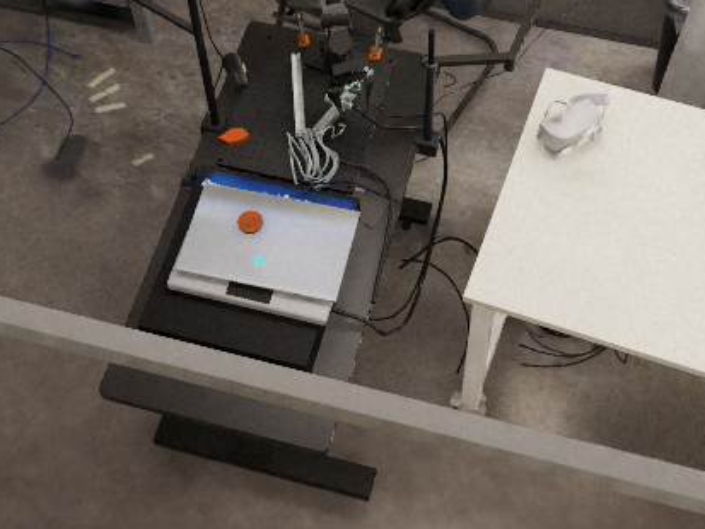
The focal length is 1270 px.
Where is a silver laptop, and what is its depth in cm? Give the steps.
Pixel: (214, 263)
Edges: (188, 232), (344, 269)
Size in pixels = √((344 - 188)² + (269 - 232)²) = 160 px
Physical size ≈ 39.8 cm
Distance = focal length × physical size / size in pixels = 1270 × 39.8 / 160 = 315.9 cm
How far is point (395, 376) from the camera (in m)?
3.818
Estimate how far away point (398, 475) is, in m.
3.647
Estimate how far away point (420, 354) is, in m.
3.855
